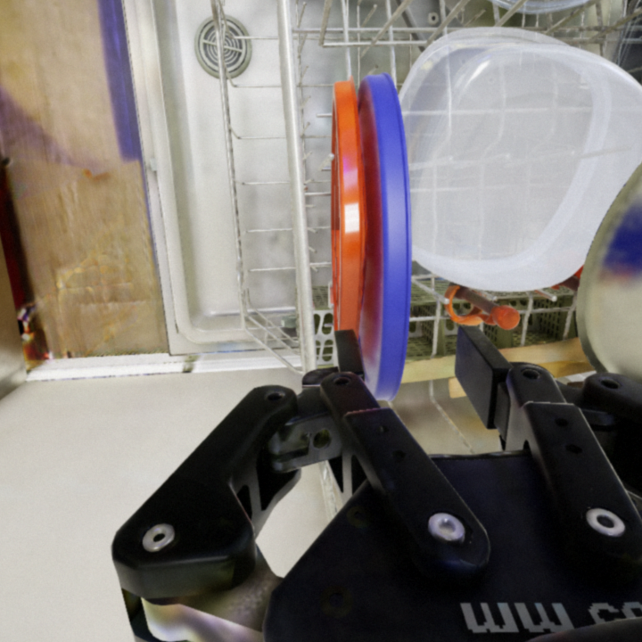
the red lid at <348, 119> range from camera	22.5 centimetres
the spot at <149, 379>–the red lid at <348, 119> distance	70.2 centimetres
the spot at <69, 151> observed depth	80.1 centimetres
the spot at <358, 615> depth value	6.5 centimetres
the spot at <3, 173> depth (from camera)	80.1 centimetres
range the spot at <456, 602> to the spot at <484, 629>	0.6 centimetres
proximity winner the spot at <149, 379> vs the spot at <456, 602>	the spot at <456, 602>
